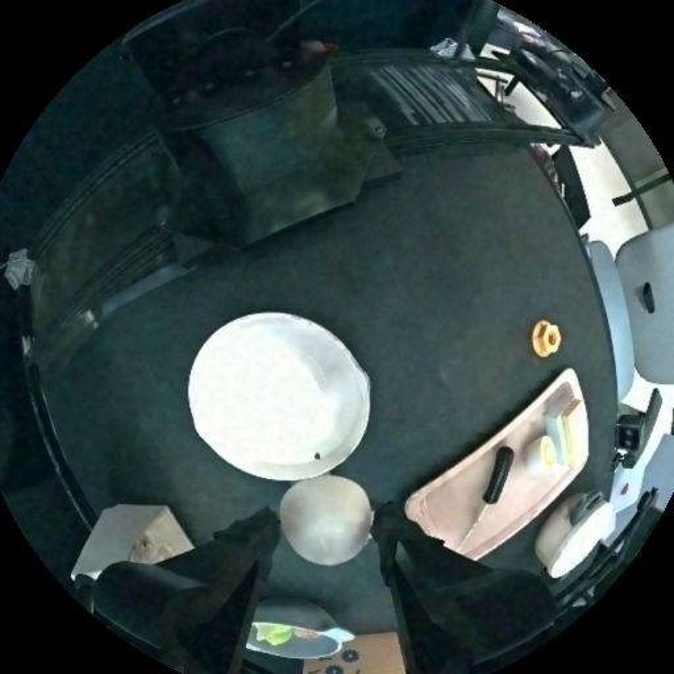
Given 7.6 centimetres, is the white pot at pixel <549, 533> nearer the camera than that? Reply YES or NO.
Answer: NO
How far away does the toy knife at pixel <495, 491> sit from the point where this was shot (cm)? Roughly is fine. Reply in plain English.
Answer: The toy knife at pixel <495, 491> appears at a camera distance of 17 centimetres.
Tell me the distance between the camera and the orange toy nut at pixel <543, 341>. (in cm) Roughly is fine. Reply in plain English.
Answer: The orange toy nut at pixel <543, 341> is at a depth of 18 centimetres.
